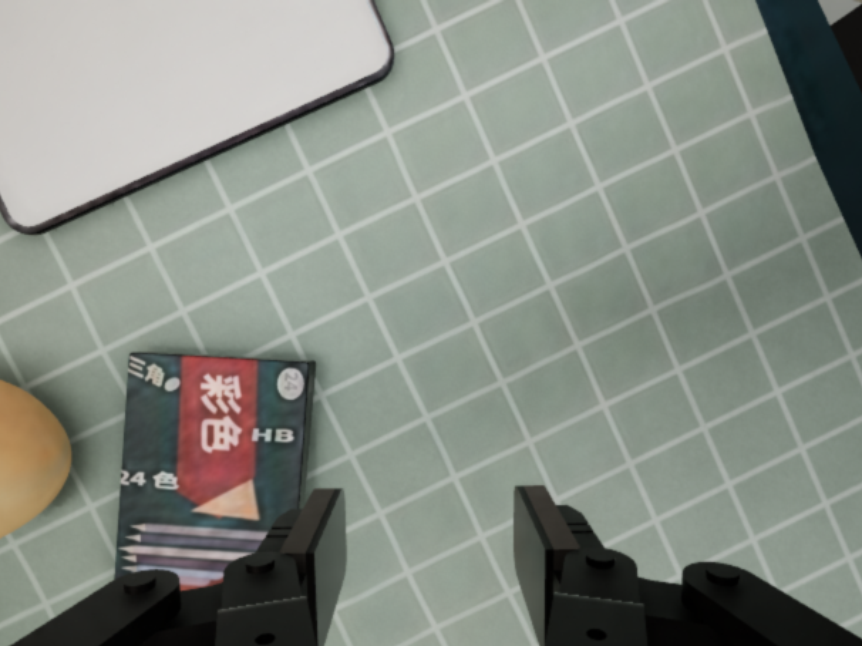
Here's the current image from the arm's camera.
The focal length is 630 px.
- the point at (209, 43) depth estimate: 32.7 centimeters
- gap fingertips the point at (381, 41): 27.0 centimeters
- the point at (209, 43) in-plane end effector correction: 11.3 centimeters to the left / 17.5 centimeters up
- EE-frame delta to the point at (115, 154): 16.2 centimeters to the left / 11.9 centimeters up / 19.5 centimeters forward
